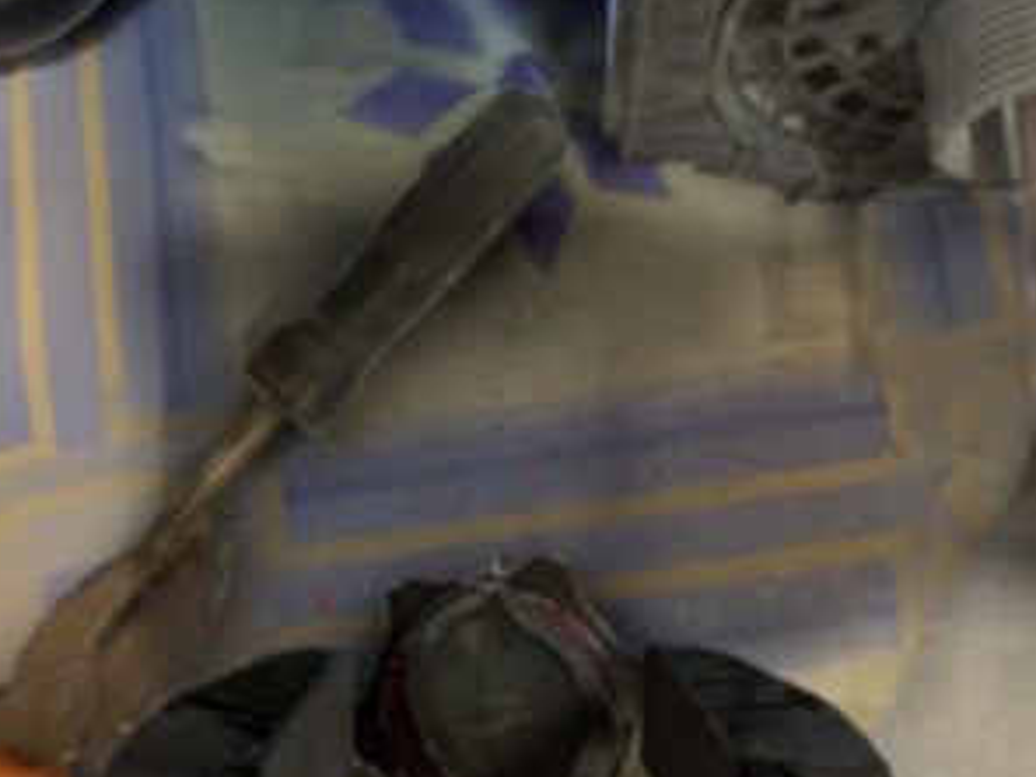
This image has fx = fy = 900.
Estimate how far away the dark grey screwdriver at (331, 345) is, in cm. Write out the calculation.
True span ≈ 13.4 cm
Endpoints: (148, 542), (554, 108)
Span in the image = √((554 - 148)² + (542 - 108)²) = 594 px
Depth = focal length · true span / span in the image = 900 · 13.4 / 594 = 20.3 cm
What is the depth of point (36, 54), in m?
0.229
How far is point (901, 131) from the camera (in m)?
0.199
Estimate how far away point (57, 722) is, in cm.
19.9
